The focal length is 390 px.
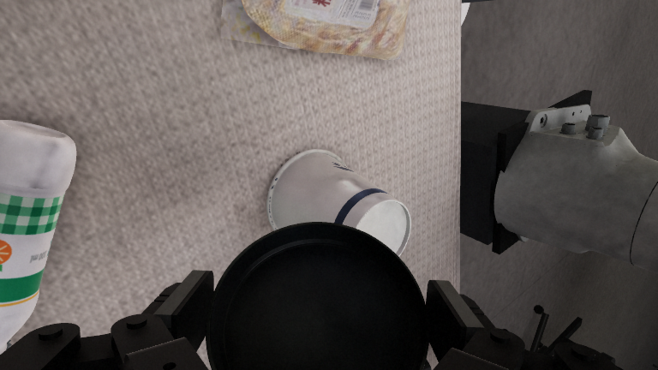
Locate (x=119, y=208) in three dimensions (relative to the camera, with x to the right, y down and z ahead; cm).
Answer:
(-12.5, 1.4, 23.2)

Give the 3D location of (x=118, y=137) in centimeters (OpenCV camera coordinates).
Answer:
(-12.1, -2.7, 22.2)

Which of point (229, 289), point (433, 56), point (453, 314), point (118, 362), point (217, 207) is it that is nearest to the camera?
point (118, 362)

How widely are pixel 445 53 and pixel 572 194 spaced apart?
0.695ft

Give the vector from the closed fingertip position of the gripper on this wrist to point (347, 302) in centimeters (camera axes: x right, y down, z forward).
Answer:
(1.1, 0.5, 0.6)

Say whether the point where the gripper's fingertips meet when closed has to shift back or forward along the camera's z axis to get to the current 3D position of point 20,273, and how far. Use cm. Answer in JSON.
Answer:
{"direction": "forward", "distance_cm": 3.0}

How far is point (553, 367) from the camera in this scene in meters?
0.10

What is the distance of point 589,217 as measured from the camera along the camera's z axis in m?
0.41

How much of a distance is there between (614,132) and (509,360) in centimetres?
49.8

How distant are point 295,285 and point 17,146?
134 mm

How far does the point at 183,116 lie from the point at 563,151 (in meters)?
0.40

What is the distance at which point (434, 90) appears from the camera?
1.191 ft

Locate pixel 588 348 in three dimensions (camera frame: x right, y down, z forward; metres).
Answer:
(0.065, 0.041, 0.097)

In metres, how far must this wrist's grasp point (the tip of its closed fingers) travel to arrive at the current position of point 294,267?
0.02

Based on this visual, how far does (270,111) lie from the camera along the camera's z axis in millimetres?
274

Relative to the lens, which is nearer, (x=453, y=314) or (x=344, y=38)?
(x=453, y=314)

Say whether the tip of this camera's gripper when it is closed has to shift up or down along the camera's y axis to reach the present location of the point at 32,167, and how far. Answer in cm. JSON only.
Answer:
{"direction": "up", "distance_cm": 5.1}

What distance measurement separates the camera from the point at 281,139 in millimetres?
286

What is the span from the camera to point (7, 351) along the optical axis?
8.8 centimetres

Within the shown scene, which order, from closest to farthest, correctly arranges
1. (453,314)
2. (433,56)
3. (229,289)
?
1. (453,314)
2. (229,289)
3. (433,56)

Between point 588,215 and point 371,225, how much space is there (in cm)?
29.4

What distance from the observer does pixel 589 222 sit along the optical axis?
0.41 metres

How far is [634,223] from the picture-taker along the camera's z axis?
14.76 inches

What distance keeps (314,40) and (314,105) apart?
49mm

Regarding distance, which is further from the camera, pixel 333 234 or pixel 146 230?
pixel 146 230

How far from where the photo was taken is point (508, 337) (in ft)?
0.33
